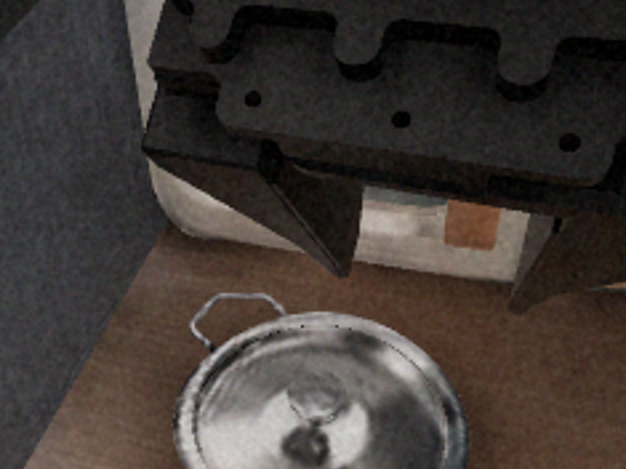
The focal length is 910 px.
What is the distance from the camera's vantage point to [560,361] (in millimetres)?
367

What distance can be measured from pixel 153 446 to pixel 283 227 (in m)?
0.182

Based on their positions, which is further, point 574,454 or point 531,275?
point 574,454

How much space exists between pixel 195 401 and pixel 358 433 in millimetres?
56

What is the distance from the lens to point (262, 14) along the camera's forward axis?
0.127 metres

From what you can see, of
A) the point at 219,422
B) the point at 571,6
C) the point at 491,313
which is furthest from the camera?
the point at 491,313

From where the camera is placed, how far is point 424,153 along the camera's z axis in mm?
121

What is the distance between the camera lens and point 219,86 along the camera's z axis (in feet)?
0.434

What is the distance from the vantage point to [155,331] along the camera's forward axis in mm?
375

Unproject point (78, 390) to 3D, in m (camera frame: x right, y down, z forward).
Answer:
(-0.093, 0.062, 0.351)

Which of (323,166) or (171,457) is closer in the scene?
(323,166)

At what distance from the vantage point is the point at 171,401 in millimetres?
348

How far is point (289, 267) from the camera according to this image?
0.404 metres

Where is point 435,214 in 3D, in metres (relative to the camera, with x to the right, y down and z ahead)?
(0.047, -0.007, 0.386)

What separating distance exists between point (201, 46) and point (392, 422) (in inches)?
7.73

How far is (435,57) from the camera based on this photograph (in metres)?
0.124

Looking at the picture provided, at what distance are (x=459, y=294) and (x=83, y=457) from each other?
16.7cm
